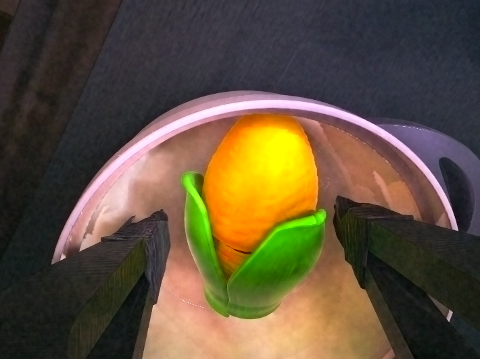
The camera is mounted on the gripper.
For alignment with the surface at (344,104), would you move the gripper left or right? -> right
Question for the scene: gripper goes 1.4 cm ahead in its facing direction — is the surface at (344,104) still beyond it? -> yes
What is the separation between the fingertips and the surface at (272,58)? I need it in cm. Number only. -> 5.8
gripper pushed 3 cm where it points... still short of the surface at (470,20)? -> yes
